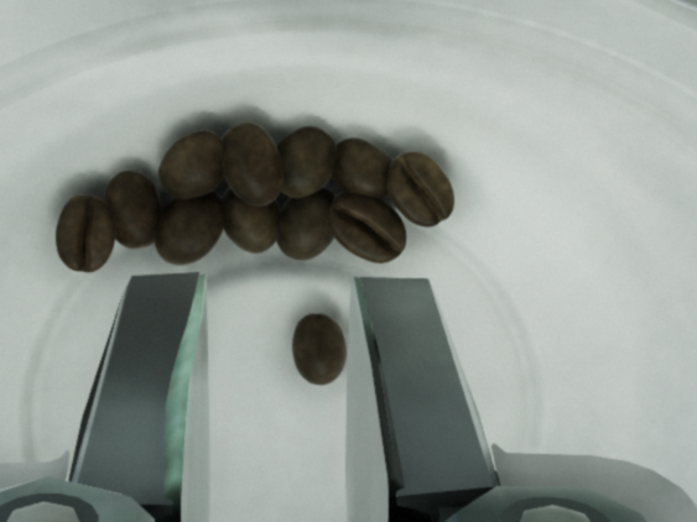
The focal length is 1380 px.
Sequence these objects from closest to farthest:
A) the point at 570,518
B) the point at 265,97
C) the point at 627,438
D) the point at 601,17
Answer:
the point at 570,518, the point at 601,17, the point at 265,97, the point at 627,438

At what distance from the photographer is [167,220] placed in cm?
18.1

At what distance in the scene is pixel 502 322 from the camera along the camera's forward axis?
19.7cm

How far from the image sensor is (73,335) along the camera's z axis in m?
0.192

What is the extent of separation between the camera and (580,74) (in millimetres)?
140

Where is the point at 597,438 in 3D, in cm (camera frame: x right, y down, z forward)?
(3.6, 2.6, 20.2)

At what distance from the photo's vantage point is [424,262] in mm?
193

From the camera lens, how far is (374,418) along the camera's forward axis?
0.092 m

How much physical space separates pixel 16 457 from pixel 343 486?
48 millimetres

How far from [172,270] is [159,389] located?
9.9 cm

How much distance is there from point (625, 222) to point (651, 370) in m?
0.025

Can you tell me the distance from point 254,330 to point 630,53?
79 mm

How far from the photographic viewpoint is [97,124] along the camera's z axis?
17.3 cm

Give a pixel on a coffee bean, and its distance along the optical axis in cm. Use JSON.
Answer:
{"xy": [311, 363], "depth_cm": 18.9}

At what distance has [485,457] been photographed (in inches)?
3.40

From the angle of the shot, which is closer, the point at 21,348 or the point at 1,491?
the point at 1,491

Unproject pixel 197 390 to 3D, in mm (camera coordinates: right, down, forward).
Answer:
(-11, 9, 100)

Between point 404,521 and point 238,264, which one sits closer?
point 404,521
